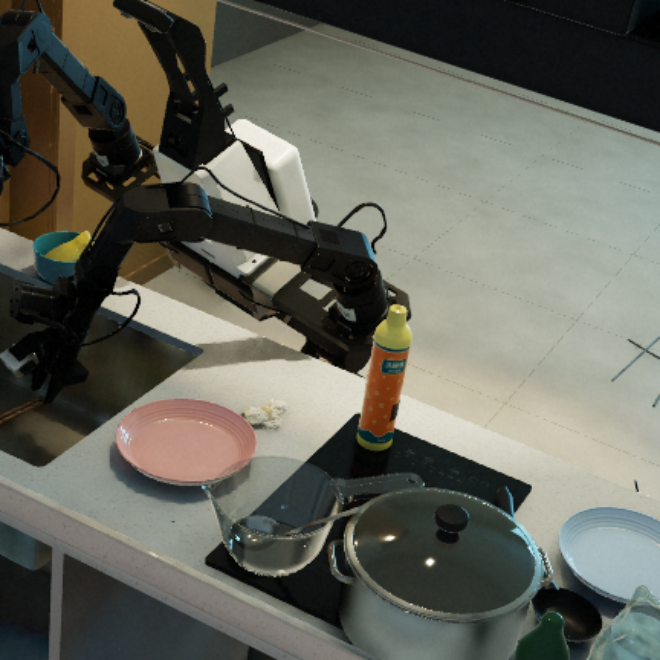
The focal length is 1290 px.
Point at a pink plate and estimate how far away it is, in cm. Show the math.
Pixel: (222, 434)
Endpoints: (116, 442), (256, 442)
Span in pixels = 256 - 116 = 140 px
Real span ~ 19.7 cm
Depth = focal length * real span / span in pixels = 1290 * 19.7 / 140 = 181.5 cm
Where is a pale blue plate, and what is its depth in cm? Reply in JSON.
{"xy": [643, 543], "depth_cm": 184.7}
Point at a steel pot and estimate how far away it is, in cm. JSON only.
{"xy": [498, 642], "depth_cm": 153.5}
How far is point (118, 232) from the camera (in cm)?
193.4
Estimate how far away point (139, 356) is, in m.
2.155
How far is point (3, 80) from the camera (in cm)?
211.1
